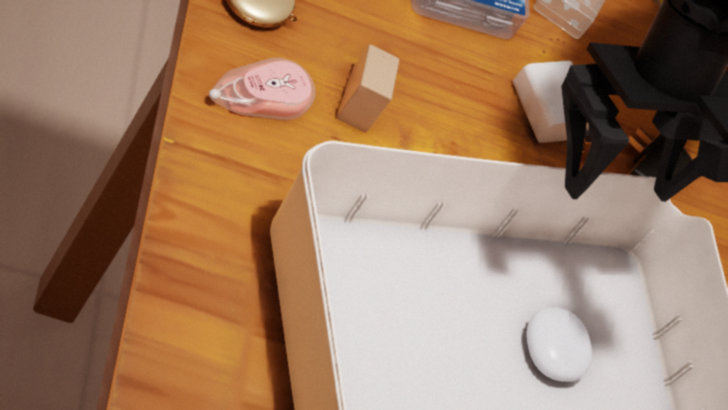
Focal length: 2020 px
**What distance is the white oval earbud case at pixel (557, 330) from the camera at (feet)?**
5 feet

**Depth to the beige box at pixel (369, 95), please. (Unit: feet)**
5 feet

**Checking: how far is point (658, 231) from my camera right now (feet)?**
5 feet

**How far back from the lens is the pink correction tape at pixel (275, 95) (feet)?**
5 feet

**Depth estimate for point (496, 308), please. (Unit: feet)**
5 feet

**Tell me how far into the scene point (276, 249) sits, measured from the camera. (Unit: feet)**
5 feet

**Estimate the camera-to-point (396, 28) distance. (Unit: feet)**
5 feet

